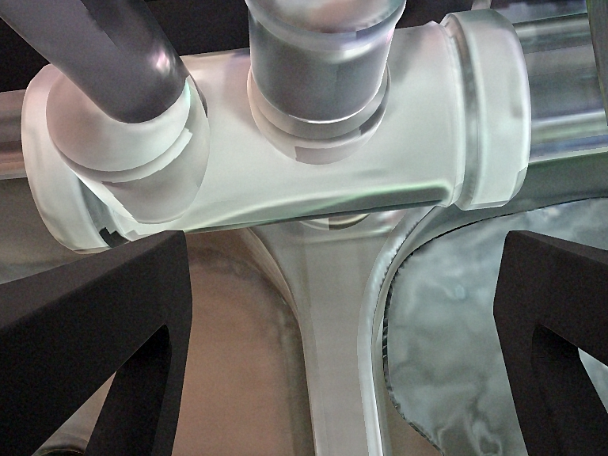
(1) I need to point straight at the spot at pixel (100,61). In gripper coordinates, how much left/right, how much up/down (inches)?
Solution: Left by 1.9 inches, up by 0.7 inches.
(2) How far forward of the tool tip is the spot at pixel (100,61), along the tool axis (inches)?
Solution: 2.1 inches.
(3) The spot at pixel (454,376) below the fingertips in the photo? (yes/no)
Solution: Yes.
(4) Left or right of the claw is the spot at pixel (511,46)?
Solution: Right.
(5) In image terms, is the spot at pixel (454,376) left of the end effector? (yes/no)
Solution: No.
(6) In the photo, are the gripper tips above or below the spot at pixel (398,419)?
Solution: Above.
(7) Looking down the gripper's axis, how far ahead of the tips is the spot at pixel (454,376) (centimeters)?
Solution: 14.2 centimeters.
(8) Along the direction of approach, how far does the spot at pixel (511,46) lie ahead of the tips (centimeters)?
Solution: 10.6 centimeters.
